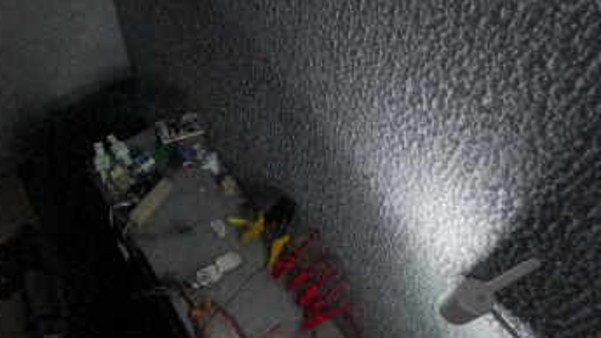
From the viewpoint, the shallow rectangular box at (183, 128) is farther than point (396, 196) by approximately 59.4 cm.
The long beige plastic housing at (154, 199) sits 113.9 cm from the camera.
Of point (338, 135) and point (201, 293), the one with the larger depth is point (201, 293).
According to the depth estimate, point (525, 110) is 48.0 cm from the camera.
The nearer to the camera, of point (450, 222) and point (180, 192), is point (450, 222).
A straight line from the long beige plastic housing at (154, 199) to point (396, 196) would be 65.3 cm long.
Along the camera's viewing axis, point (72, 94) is 174.5 cm out.
